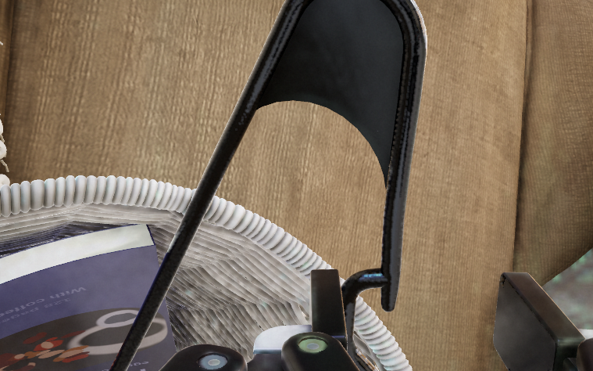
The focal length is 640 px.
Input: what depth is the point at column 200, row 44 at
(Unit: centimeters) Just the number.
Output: 50.3
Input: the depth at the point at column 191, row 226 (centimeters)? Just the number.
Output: 22.9
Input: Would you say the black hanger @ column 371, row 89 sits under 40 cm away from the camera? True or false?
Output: True.
